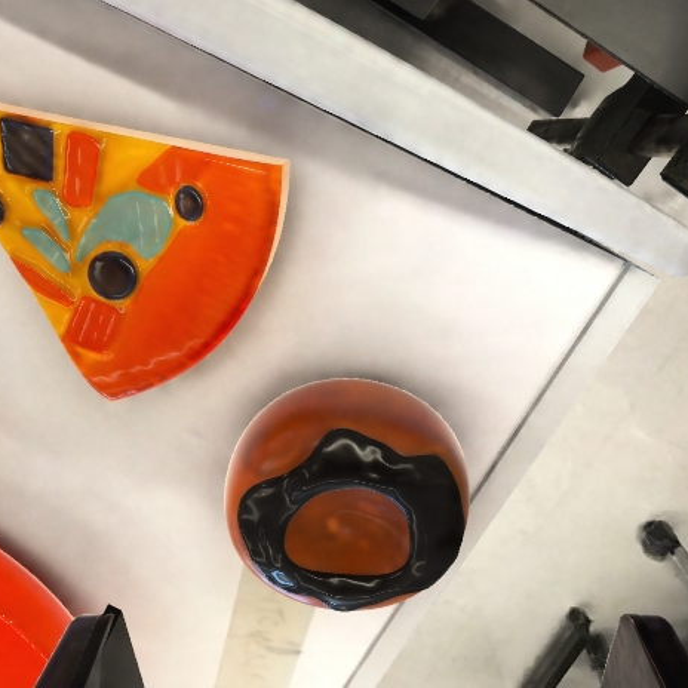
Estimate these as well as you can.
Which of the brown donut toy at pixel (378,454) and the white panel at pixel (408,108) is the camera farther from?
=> The brown donut toy.
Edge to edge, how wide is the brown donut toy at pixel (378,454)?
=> Approx. 5.6 centimetres.
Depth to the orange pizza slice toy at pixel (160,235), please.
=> Approx. 10.5 centimetres.
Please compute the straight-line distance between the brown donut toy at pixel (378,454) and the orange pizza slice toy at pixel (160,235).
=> Approx. 6.3 centimetres.
